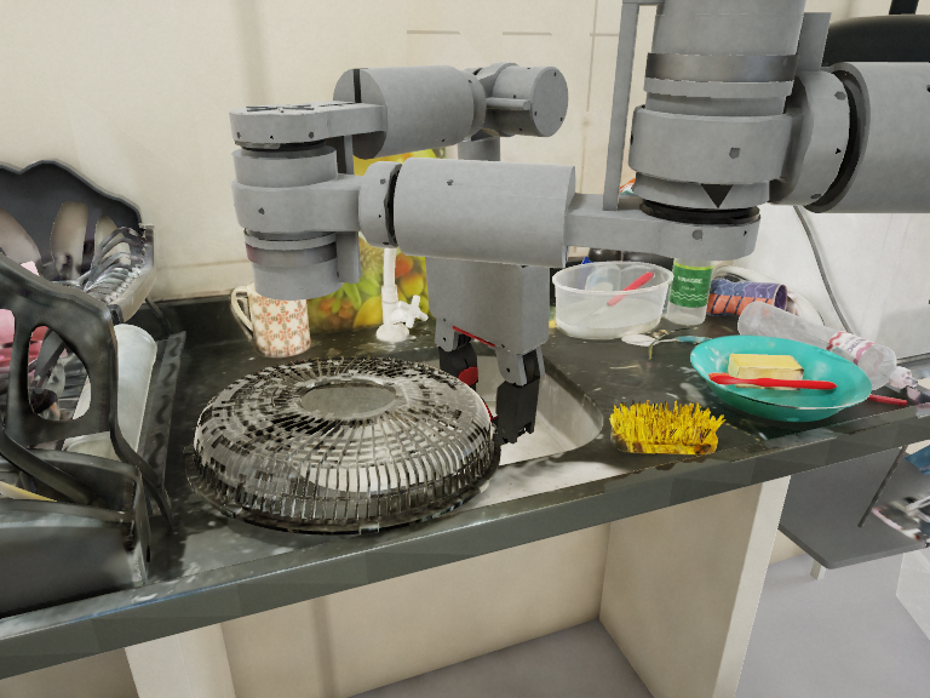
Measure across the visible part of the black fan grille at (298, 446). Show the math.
Physical size ~ 34.4 cm
Endpoints: (182, 451), (498, 439)
Size in the image = sqrt((498 - 182)**2 + (451 - 439)**2) = 316 px
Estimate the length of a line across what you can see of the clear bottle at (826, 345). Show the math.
Physical size ~ 22.8 cm
Endpoints: (742, 310), (891, 373)
Size in the image = sqrt((891 - 742)**2 + (373 - 310)**2) = 162 px
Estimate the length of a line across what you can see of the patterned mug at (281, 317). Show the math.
Physical size ~ 10.7 cm
Endpoints: (242, 322), (307, 314)
Size in the image = sqrt((307 - 242)**2 + (322 - 314)**2) = 65 px
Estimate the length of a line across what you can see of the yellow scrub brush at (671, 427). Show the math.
Physical size ~ 12.2 cm
Endpoints: (611, 425), (716, 429)
Size in the image = sqrt((716 - 611)**2 + (429 - 425)**2) = 105 px
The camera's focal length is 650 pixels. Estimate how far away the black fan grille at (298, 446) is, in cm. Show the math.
Distance = focal length * physical size / size in the image = 650 * 34.4 / 316 = 70.8 cm
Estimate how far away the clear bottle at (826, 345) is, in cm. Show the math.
Distance = focal length * physical size / size in the image = 650 * 22.8 / 162 = 91.5 cm
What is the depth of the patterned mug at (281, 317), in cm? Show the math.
Distance = focal length * physical size / size in the image = 650 * 10.7 / 65 = 107.0 cm
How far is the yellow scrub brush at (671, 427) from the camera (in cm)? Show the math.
Distance = focal length * physical size / size in the image = 650 * 12.2 / 105 = 75.5 cm
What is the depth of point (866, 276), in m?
1.04
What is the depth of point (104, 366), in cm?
56.0
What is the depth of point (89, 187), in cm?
87.9
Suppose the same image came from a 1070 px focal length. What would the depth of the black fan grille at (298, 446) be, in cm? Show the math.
Distance = focal length * physical size / size in the image = 1070 * 34.4 / 316 = 116.5 cm
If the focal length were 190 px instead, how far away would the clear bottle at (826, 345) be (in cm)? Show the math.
Distance = focal length * physical size / size in the image = 190 * 22.8 / 162 = 26.7 cm
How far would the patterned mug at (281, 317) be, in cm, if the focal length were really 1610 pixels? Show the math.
Distance = focal length * physical size / size in the image = 1610 * 10.7 / 65 = 265.0 cm
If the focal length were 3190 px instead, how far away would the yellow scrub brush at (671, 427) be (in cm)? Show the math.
Distance = focal length * physical size / size in the image = 3190 * 12.2 / 105 = 370.6 cm
